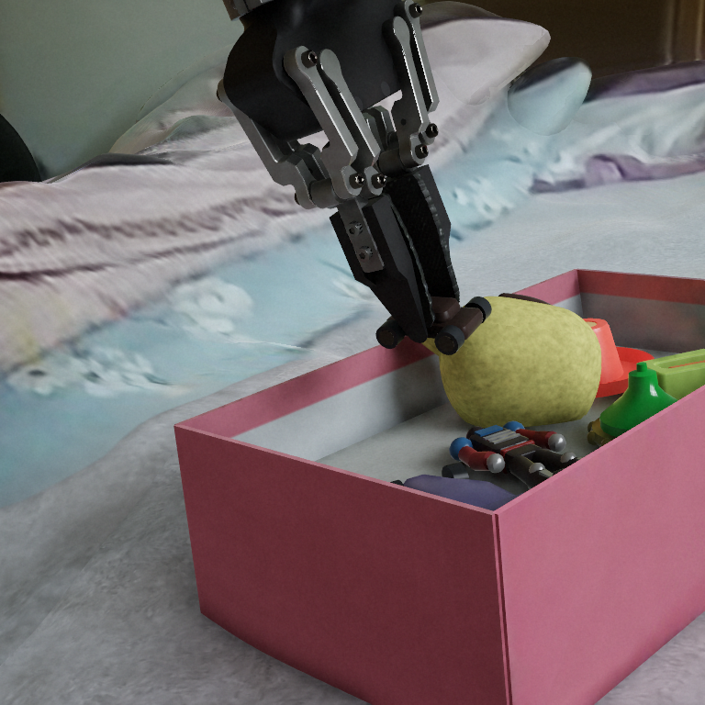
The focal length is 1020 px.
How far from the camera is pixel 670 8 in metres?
2.035

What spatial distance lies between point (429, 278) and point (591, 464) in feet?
0.381

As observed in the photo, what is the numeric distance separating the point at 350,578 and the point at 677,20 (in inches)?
76.97

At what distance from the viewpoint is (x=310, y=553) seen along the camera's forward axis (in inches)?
14.24

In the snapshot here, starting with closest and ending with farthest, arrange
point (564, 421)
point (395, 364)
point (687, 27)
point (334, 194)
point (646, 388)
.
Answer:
point (334, 194) → point (646, 388) → point (564, 421) → point (395, 364) → point (687, 27)

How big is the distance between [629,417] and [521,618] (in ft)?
0.431

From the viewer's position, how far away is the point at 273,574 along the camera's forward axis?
38.2 centimetres

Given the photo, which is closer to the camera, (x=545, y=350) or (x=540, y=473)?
(x=540, y=473)

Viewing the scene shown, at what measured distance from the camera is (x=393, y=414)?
485mm

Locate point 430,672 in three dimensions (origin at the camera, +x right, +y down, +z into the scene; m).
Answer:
(0.025, 0.104, 0.329)

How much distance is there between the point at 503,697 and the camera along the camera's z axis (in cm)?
30.7

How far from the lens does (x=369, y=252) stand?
37.3 centimetres

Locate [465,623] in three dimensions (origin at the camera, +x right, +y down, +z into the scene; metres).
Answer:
(0.035, 0.083, 0.312)

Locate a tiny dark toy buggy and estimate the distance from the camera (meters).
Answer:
(457, 329), 0.387 meters

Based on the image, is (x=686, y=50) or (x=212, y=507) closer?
(x=212, y=507)

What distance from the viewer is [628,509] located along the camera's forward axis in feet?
1.111

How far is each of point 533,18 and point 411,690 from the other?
6.641 feet

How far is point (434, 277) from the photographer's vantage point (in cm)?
40.6
